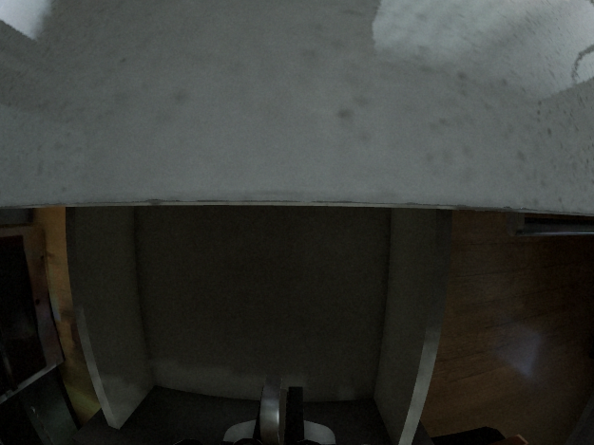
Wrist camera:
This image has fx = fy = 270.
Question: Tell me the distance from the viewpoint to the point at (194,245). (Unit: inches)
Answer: 9.0

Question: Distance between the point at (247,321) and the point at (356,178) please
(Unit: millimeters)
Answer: 199

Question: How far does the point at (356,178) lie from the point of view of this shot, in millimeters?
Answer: 73

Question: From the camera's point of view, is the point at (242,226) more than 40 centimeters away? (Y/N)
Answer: N

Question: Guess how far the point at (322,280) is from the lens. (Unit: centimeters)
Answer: 23.1

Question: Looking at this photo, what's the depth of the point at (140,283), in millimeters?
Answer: 231

